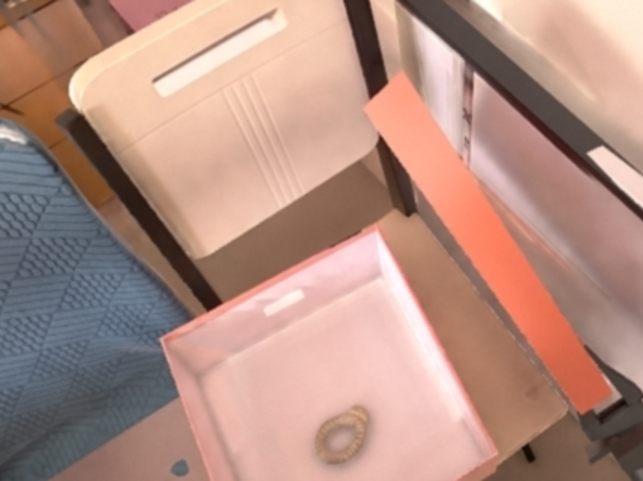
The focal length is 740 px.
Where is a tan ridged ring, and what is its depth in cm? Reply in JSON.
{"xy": [360, 412], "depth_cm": 94.6}
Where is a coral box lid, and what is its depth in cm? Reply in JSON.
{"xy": [436, 162], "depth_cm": 63.9}
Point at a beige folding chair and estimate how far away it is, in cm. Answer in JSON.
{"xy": [231, 129], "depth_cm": 83.6}
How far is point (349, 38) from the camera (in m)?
0.854
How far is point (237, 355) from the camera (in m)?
1.015
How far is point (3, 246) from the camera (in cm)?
75.1
